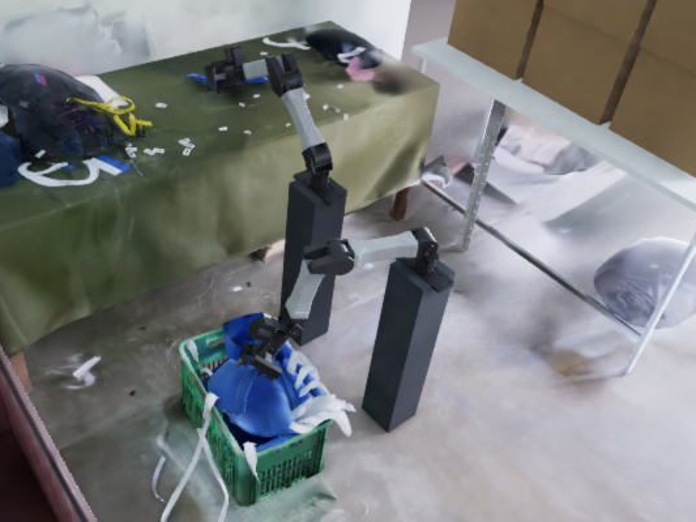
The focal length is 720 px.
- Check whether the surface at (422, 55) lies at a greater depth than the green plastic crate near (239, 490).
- Yep
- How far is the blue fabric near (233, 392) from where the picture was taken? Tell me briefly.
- 2.23 metres or so.
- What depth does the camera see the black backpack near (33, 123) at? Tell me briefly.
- Roughly 2.27 metres from the viewpoint.
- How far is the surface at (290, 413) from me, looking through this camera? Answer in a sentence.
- The depth is 2.24 metres.
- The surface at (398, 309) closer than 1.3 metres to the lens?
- Nope
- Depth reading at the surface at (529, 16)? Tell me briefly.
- Looks like 2.77 metres.
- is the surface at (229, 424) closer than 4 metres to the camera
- Yep
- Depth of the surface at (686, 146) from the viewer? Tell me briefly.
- Around 2.49 metres.
